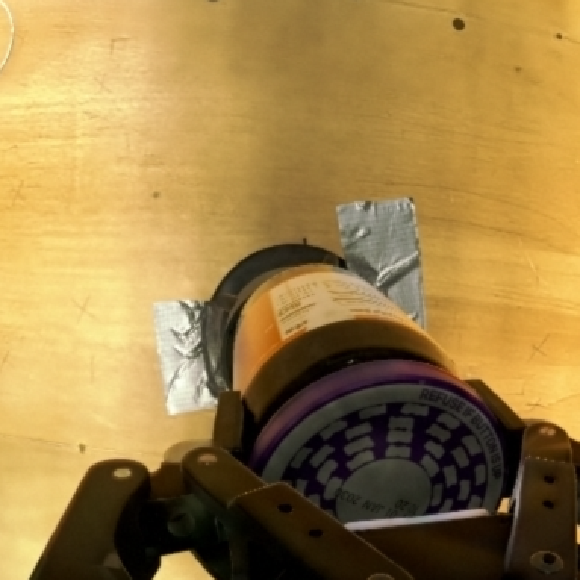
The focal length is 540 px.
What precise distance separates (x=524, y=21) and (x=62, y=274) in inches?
13.78

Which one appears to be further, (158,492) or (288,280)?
(288,280)

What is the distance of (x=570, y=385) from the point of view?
1.117 ft

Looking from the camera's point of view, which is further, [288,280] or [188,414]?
[188,414]

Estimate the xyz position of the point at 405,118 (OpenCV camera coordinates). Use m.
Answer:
(0.072, -0.105, 0.318)

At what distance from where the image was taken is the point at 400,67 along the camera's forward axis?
31.5 cm

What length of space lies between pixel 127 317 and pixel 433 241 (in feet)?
0.634

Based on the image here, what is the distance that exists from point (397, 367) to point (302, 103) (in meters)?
0.234

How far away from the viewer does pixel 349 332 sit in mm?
141

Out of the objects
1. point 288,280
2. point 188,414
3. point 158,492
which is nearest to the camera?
point 158,492

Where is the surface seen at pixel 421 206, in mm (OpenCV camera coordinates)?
(81, -51, 323)

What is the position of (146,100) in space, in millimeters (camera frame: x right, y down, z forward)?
(-86, -116, 307)

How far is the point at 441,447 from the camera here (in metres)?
0.120

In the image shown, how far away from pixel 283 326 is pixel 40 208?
0.221m

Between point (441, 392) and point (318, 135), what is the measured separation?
232mm

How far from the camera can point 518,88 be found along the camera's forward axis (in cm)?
32.1

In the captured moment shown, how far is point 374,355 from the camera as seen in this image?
0.131m

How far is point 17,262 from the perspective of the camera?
0.310 metres

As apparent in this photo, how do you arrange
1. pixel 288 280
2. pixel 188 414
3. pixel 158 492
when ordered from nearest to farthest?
1. pixel 158 492
2. pixel 288 280
3. pixel 188 414

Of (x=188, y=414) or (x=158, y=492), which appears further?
(x=188, y=414)

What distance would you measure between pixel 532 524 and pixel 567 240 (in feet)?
0.981

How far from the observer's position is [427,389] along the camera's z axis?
0.377 ft

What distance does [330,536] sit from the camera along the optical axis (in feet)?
0.268
